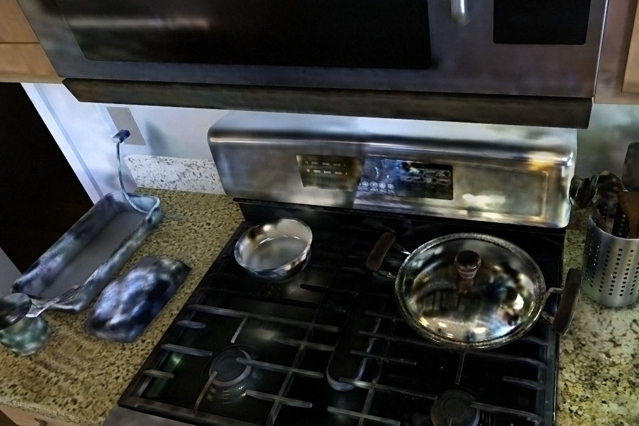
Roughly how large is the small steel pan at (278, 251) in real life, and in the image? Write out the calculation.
True span ≈ 16.5 cm
Opposite edges: (234, 250), (310, 250)
Span in the image = 310 - 234 = 76 px
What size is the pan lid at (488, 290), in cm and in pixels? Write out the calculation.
True span ≈ 26.9 cm
Opposite edges: (394, 290), (544, 290)
Span in the image = 544 - 394 = 150 px
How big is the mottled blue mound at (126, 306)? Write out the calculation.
True span ≈ 21.6 cm
Opposite edges: (100, 338), (167, 257)
Span in the image = √((167 - 100)² + (338 - 257)²) = 105 px
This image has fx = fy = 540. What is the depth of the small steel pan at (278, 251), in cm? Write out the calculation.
Distance from the camera = focal length × true span / span in the image = 540 × 16.5 / 76 = 117.2 cm
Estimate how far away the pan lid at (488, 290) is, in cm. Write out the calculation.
Distance from the camera = focal length × true span / span in the image = 540 × 26.9 / 150 = 96.8 cm
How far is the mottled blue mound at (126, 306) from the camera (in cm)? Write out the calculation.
Distance from the camera = focal length × true span / span in the image = 540 × 21.6 / 105 = 111.1 cm
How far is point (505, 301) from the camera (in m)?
0.918
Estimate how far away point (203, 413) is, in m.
0.935
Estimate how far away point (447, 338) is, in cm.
90.4
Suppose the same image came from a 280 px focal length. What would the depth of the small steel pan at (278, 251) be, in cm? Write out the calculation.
Distance from the camera = focal length × true span / span in the image = 280 × 16.5 / 76 = 60.8 cm
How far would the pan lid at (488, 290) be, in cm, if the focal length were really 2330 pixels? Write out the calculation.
Distance from the camera = focal length × true span / span in the image = 2330 × 26.9 / 150 = 417.8 cm
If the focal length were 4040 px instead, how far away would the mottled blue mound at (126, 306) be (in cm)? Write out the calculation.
Distance from the camera = focal length × true span / span in the image = 4040 × 21.6 / 105 = 831.1 cm
